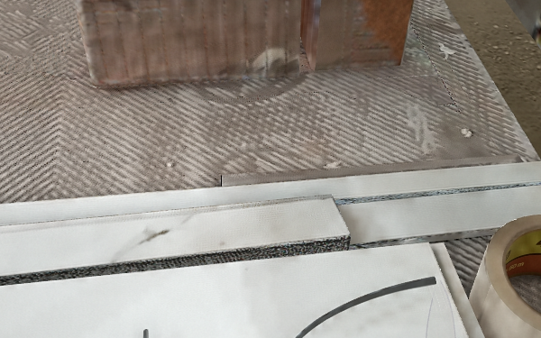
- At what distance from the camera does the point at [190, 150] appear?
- Around 0.602 metres
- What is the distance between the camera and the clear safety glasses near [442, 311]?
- Around 0.402 metres
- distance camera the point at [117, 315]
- Around 0.444 metres
